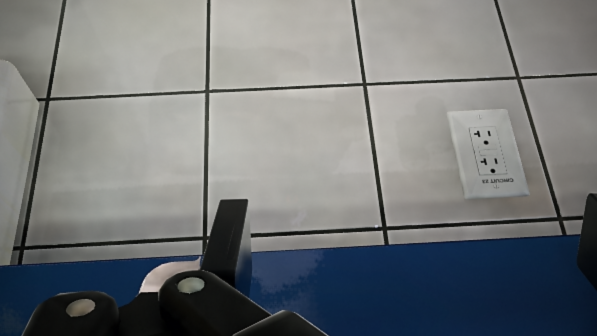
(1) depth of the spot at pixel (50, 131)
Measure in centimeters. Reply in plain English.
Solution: The scene depth at the spot at pixel (50, 131) is 76 centimeters.
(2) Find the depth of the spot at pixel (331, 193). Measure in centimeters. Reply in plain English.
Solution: The scene depth at the spot at pixel (331, 193) is 72 centimeters.
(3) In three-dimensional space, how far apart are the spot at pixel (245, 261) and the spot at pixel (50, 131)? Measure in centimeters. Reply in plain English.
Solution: Measured in 3D, the distance from the spot at pixel (245, 261) to the spot at pixel (50, 131) is 69 centimeters.
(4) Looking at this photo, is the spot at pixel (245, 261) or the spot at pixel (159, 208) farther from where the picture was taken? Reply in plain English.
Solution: Comparing the spot at pixel (159, 208) and the spot at pixel (245, 261), the more distant object is the spot at pixel (159, 208).
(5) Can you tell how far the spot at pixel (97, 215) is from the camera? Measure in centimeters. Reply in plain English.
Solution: In camera coordinates, the spot at pixel (97, 215) has a depth of 70 centimeters.
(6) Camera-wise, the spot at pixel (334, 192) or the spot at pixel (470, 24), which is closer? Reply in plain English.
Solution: Between the spot at pixel (470, 24) and the spot at pixel (334, 192), the nearer to the camera turns out to be the spot at pixel (334, 192).
